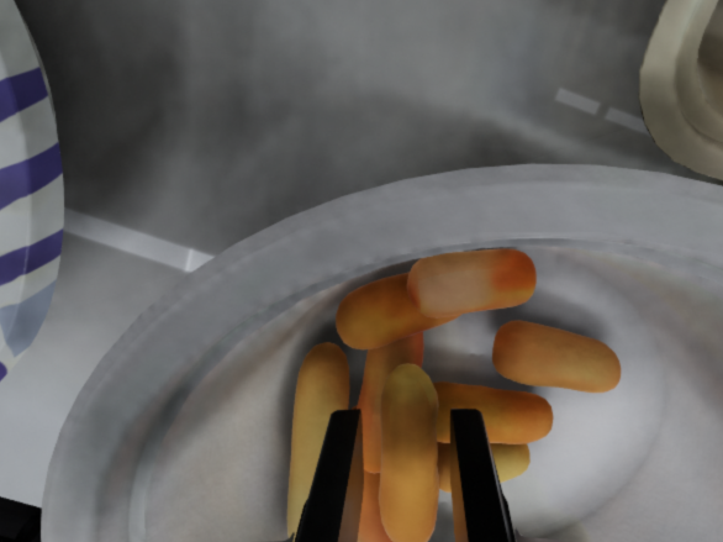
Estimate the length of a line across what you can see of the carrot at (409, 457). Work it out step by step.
True size ≈ 1.3 cm
Endpoints: (381, 457), (437, 457)
Apparent size = 437 − 381 = 56 px
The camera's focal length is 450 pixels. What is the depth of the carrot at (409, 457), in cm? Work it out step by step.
Depth = focal length × true size ÷ apparent size = 450 × 1.3 ÷ 56 = 10.4 cm
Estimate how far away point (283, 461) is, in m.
0.121
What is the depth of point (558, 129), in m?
0.106
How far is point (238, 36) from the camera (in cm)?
10.2
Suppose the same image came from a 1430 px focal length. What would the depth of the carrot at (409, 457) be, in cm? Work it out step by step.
Depth = focal length × true size ÷ apparent size = 1430 × 1.3 ÷ 56 = 33.2 cm
